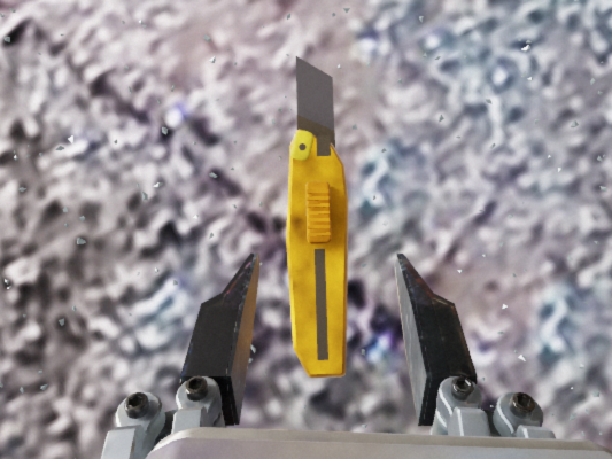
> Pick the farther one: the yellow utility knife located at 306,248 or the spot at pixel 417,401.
The yellow utility knife located at 306,248.
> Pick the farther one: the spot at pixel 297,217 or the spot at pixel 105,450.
The spot at pixel 297,217.
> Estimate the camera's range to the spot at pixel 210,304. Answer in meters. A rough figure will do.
Around 0.14 m.
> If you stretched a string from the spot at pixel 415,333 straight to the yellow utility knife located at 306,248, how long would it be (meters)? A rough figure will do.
Around 0.08 m.
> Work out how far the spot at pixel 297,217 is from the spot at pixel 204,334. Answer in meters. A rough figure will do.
Around 0.09 m.
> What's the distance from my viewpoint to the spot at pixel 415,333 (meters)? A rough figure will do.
Around 0.14 m.
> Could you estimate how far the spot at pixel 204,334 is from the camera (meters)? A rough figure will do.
Around 0.13 m.
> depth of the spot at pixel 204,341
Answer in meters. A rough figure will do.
Around 0.13 m.
